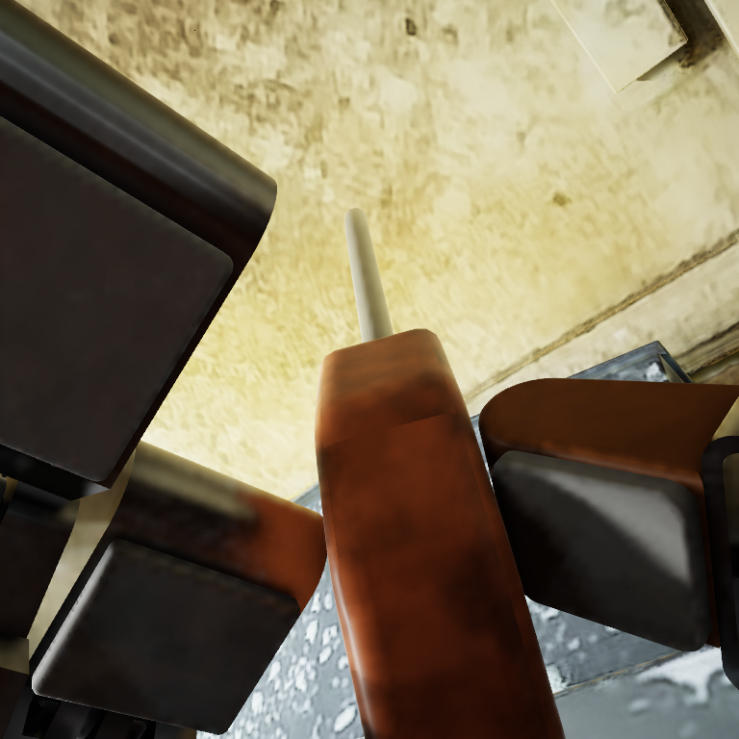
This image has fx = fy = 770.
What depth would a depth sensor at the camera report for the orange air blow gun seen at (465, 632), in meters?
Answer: 0.082 meters from the camera.
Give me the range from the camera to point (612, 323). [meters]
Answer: Roughly 0.600 meters.
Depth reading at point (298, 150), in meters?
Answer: 0.518 meters, roughly.
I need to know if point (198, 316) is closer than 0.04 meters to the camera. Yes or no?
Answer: no
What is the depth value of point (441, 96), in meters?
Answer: 0.490 meters or so.
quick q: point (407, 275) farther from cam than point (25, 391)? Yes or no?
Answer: yes
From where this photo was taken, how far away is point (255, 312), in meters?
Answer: Point (255, 312) sits about 0.611 meters away.
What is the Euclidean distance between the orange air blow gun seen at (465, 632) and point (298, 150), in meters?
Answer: roughly 0.474 meters
